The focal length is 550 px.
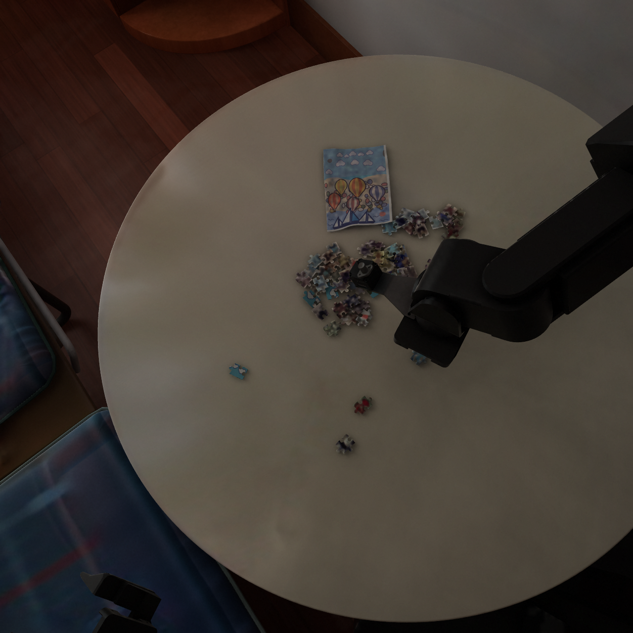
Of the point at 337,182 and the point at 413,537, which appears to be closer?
the point at 413,537

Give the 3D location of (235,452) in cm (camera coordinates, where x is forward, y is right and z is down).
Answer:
(69.1, -10.2, 17.0)

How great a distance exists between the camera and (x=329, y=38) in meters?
1.727

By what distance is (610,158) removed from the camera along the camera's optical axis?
46.7 centimetres

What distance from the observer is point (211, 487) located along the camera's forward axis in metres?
0.679

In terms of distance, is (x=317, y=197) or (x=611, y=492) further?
(x=317, y=197)

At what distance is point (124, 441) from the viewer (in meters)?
0.707

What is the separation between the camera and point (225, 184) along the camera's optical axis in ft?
2.691

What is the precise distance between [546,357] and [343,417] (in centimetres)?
26.7

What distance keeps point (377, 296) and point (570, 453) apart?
0.994ft

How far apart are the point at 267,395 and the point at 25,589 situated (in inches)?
17.52

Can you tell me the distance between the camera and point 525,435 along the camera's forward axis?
67.0 centimetres

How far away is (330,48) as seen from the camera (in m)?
1.762

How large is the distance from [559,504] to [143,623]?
1.528ft

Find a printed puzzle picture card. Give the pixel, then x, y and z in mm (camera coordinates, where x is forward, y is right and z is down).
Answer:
[366, 200], at (789, 72, -166)

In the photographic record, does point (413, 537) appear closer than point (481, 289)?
No

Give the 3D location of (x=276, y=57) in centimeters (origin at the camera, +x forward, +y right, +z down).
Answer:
(186.1, -13.6, -87.1)

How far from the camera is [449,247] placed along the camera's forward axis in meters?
0.499
